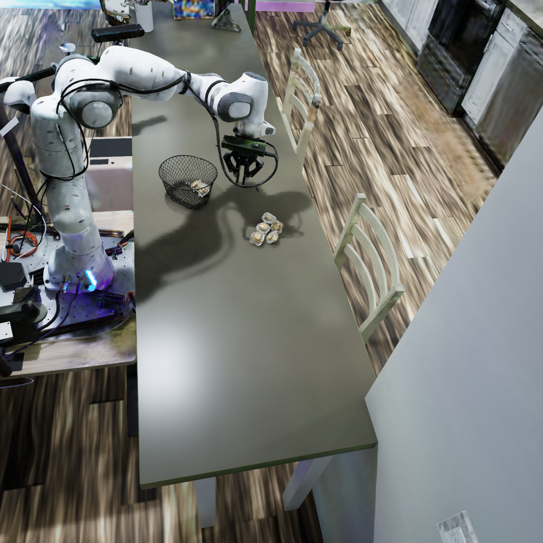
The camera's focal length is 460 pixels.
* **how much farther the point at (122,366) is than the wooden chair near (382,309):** 0.68 meters.
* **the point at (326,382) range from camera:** 1.25 meters.
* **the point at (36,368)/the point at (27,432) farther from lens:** The point at (27,432).
